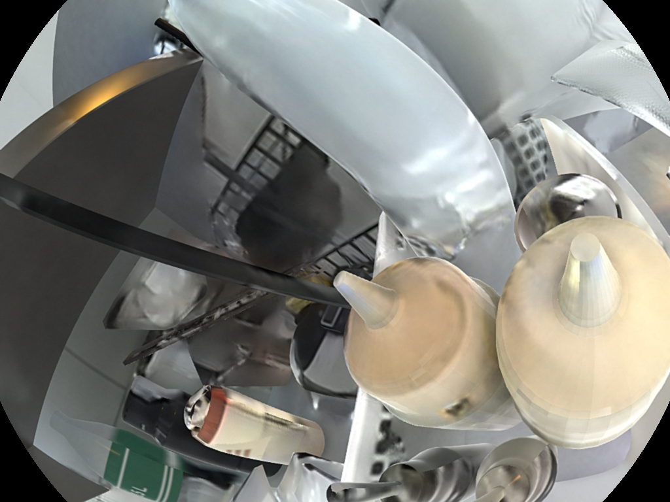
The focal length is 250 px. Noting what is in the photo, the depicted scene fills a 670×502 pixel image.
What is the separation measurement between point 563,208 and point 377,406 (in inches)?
5.99

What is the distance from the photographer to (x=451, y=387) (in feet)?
0.20

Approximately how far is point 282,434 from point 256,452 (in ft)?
0.12

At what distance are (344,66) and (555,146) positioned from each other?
155mm

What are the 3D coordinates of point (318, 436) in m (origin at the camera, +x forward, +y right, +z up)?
(0.243, -0.020, -0.220)

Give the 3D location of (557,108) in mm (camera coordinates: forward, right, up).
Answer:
(103, 149, 96)

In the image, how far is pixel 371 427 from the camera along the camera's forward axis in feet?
0.36

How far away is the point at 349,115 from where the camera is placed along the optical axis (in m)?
0.11

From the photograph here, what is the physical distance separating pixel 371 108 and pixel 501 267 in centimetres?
11.9

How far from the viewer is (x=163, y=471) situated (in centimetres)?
17.1

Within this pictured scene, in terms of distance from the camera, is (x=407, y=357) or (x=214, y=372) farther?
(x=214, y=372)

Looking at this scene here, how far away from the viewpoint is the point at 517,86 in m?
0.11

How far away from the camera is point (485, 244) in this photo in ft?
0.42

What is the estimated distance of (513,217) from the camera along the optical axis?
0.427 ft

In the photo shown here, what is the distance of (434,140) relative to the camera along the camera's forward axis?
11.0 centimetres

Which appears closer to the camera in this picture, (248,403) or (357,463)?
(357,463)

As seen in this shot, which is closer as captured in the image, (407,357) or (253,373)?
(407,357)
